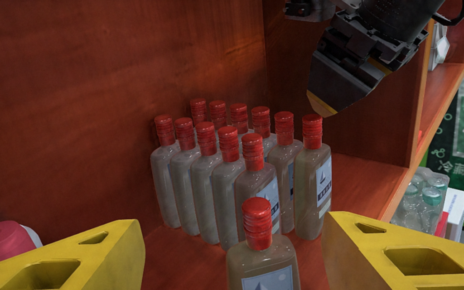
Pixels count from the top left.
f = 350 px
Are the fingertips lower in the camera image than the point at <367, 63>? Yes.
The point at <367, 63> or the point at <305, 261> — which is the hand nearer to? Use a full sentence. When the point at <367, 63> and the point at <305, 261> are compared by distance to the fingertips, the closer is the point at <367, 63>.
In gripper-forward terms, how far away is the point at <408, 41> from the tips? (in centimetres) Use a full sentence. In the pointing direction, the distance still to close between the jaws and the point at <408, 41> is 23.2 cm.
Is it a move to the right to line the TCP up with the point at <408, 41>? yes
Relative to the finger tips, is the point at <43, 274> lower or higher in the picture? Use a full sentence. The point at <43, 274> is lower in the picture.
